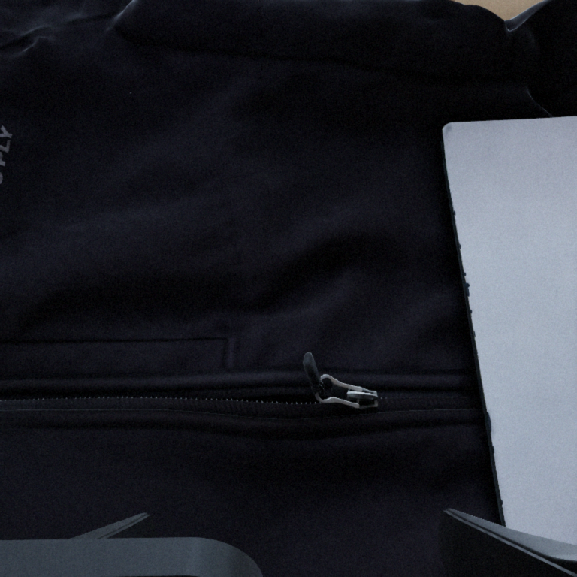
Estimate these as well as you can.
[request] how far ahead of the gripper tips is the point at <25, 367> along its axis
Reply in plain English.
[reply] About 4.1 inches.
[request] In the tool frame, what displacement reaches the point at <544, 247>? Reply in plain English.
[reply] The hand-frame displacement from the fingertips to the point at <544, 247> is 4.5 inches to the right, 0.5 inches up and 5.6 inches forward.
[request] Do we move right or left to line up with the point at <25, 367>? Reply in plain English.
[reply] Confirmed: left.
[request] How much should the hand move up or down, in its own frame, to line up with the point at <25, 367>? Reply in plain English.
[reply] The up/down move of the end effector in its own frame that lines it up with the point at <25, 367> is 1.0 inches down.
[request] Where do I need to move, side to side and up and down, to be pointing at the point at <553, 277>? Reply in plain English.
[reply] Roughly 4.5 inches to the right and 0.2 inches up.
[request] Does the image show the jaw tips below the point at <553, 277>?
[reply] Yes.
